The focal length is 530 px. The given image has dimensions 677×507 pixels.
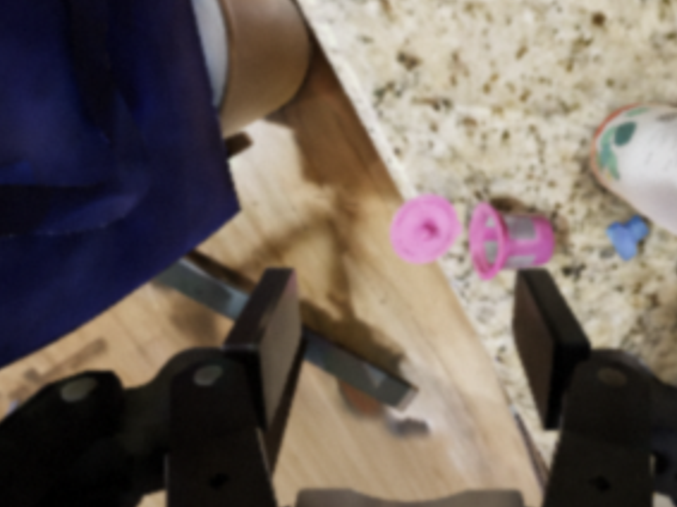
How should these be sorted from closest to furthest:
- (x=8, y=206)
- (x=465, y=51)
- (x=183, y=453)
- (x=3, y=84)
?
(x=183, y=453) → (x=8, y=206) → (x=3, y=84) → (x=465, y=51)

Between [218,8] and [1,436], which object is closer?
[1,436]

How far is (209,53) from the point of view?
21.25 inches

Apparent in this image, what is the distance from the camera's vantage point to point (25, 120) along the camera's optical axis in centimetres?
31.5

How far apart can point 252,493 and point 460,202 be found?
0.318 metres

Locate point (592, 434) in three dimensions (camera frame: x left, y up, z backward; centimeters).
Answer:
(-3.8, -2.7, -7.7)

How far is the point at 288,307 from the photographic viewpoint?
0.128 metres

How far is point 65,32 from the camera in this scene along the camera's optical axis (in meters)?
0.343

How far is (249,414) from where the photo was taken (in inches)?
3.48

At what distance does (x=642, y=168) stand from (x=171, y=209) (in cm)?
35.4

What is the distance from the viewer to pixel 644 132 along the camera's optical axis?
0.276 metres

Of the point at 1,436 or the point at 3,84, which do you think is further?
the point at 3,84

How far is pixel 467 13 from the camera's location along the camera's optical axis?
0.318 metres

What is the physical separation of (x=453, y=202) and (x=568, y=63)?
0.119 metres

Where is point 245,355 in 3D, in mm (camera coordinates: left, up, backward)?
(17, -19, -105)

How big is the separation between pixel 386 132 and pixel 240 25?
0.319 m

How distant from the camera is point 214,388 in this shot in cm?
9.5
